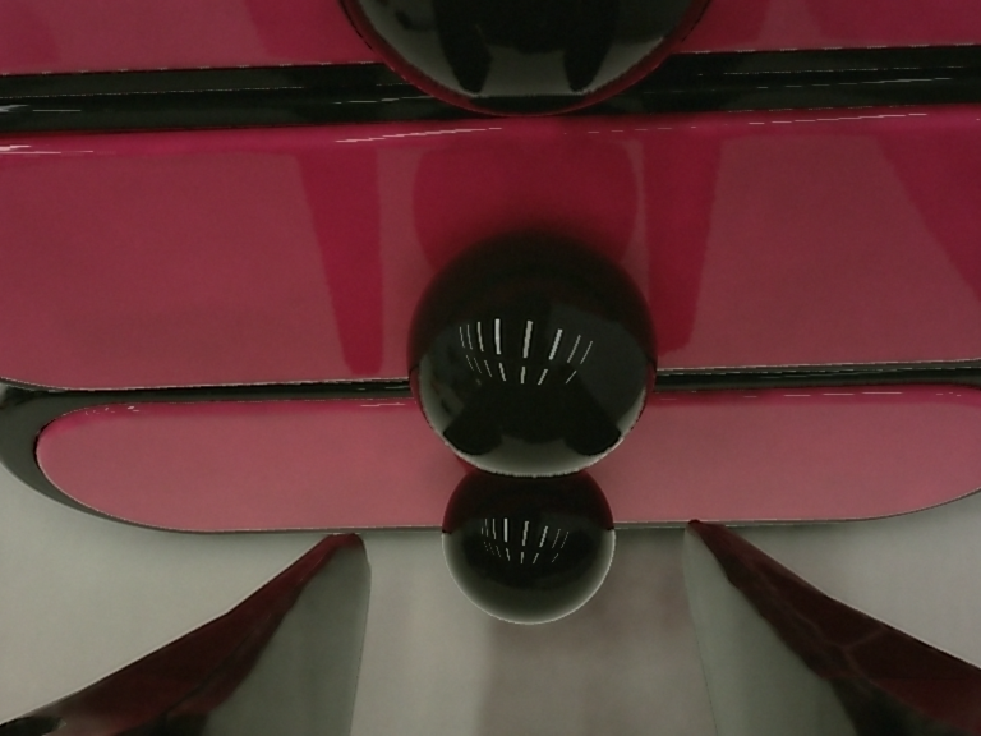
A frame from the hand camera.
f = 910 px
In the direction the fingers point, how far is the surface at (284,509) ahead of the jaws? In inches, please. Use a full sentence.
Along the tool axis, the surface at (284,509) sits beyond the tool tip by 1.0 in.
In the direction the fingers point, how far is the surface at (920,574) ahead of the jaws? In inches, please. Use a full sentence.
Along the tool axis, the surface at (920,574) sits beyond the tool tip by 0.8 in.
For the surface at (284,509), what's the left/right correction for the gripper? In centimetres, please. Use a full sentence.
The side offset from the fingertips to the surface at (284,509) works out to 4.6 cm to the left.
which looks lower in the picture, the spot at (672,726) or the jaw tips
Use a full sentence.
In the picture, the spot at (672,726) appears lower than the jaw tips.
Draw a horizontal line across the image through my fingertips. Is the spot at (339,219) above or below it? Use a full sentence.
The spot at (339,219) appears above the fingertips in the image.
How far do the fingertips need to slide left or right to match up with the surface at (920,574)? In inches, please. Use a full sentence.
Measured sideways from the fingers, the position of the surface at (920,574) is 3.4 in to the right.
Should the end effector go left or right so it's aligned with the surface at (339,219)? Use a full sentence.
Relative to my fingers, the surface at (339,219) is on my left.
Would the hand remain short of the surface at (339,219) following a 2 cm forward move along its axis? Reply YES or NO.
NO
